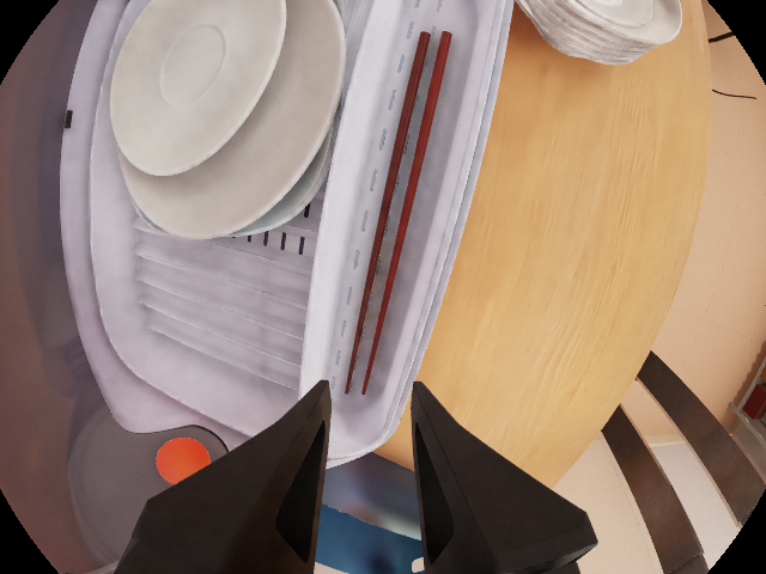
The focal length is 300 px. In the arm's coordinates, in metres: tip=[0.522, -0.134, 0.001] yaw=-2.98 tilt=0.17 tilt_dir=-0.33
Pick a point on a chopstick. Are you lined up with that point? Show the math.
Chopstick: pixel (401, 231)
Where the gripper would land: (396, 299)
Offset right in the picture ≈ 0.001 m
Offset up in the picture ≈ 0.045 m
Picture right, in the arm's axes = (cos(yaw), sin(yaw)) = (cos(-2.98), sin(-2.98)) = (-0.987, -0.161)
Picture up, in the arm's axes = (-sin(yaw), cos(yaw)) = (0.161, -0.987)
Move = offset right × picture right + offset up × picture up = 0.001 × (-0.987, -0.161) + 0.045 × (0.161, -0.987) = (0.006, -0.045) m
New position = tip + move = (0.522, -0.134) + (0.006, -0.045) = (0.528, -0.179) m
Length of the move = √(0.006² + (-0.045)²) = 0.045 m
Lined up (within 0.02 m)? 0.045 ≥ 0.02, so no
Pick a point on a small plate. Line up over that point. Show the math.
Small plate: pixel (182, 60)
Where the gripper would land: (396, 299)
Offset right in the picture ≈ -0.135 m
Offset up in the picture ≈ 0.164 m
Picture right, in the arm's axes = (cos(yaw), sin(yaw)) = (cos(-2.98), sin(-2.98)) = (-0.987, -0.161)
Picture up, in the arm's axes = (-sin(yaw), cos(yaw)) = (0.161, -0.987)
Move = offset right × picture right + offset up × picture up = -0.135 × (-0.987, -0.161) + 0.164 × (0.161, -0.987) = (0.160, -0.140) m
New position = tip + move = (0.522, -0.134) + (0.160, -0.140) = (0.682, -0.274) m
Length of the move = √(0.160² + (-0.140)²) = 0.213 m
Already lined up (within 0.02 m)? 0.213 ≥ 0.02, so no
